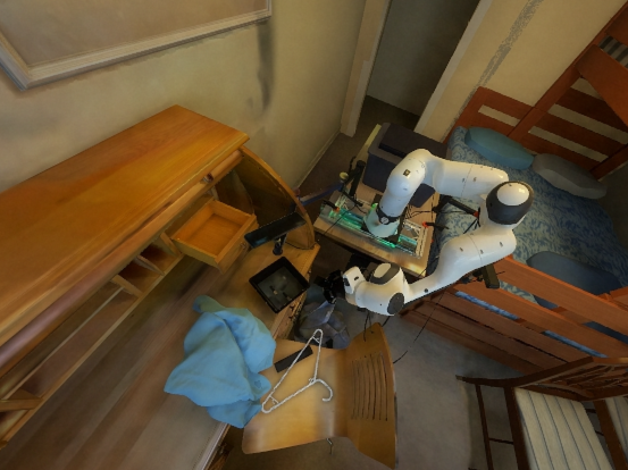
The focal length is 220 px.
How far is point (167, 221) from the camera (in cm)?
53.6
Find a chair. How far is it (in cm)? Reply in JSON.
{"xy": [308, 421], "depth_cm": 95.0}
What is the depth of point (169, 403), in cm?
63.3
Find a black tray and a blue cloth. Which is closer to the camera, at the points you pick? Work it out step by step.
Black tray: at (277, 273), depth ~ 90.4 cm
Blue cloth: at (232, 343), depth ~ 64.5 cm
Depths: 64.5 < 90.4
Answer: blue cloth
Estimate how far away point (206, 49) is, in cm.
75.7
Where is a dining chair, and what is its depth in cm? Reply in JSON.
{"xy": [553, 445], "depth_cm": 105.7}
